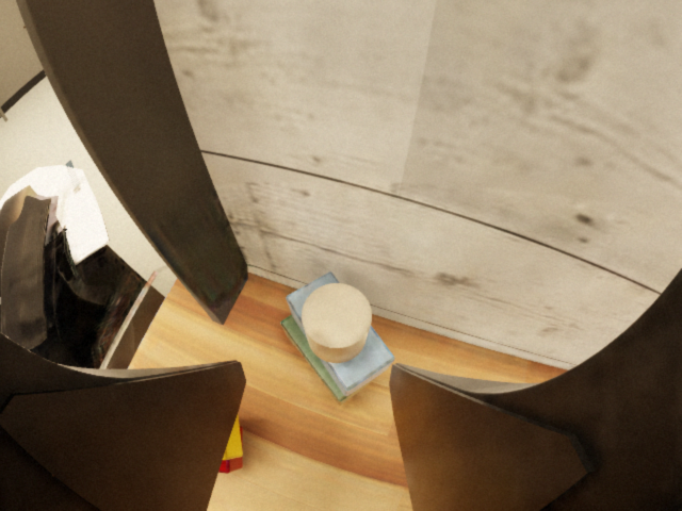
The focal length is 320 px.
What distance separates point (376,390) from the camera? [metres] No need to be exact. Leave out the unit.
0.19
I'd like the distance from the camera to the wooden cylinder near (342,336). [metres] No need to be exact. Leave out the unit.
0.12
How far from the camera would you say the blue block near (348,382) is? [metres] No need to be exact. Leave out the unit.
0.14
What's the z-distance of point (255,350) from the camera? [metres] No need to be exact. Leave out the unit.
0.21
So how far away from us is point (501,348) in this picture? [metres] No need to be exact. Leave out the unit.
0.20
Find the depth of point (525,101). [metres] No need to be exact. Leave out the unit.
0.07
